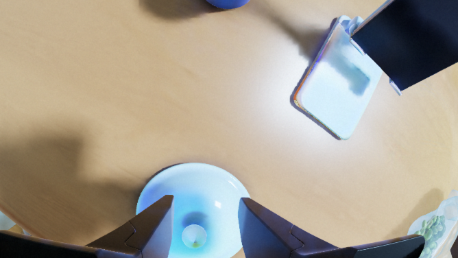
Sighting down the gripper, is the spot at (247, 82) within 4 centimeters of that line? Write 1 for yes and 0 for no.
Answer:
0
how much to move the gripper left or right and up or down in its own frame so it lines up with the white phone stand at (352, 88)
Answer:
13.6 centimeters to the right / 6.2 centimeters up
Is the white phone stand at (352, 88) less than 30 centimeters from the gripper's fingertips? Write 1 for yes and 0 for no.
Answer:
1
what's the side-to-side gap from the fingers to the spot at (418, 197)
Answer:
28.3 centimeters to the right
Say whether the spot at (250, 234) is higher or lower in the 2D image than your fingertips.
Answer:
lower
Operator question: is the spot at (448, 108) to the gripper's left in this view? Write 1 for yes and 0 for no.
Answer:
0
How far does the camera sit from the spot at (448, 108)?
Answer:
18.2 centimeters
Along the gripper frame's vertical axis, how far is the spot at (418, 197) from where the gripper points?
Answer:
5.7 centimeters down
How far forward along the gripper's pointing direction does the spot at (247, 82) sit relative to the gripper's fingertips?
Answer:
9.3 centimeters
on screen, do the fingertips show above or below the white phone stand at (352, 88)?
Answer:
below
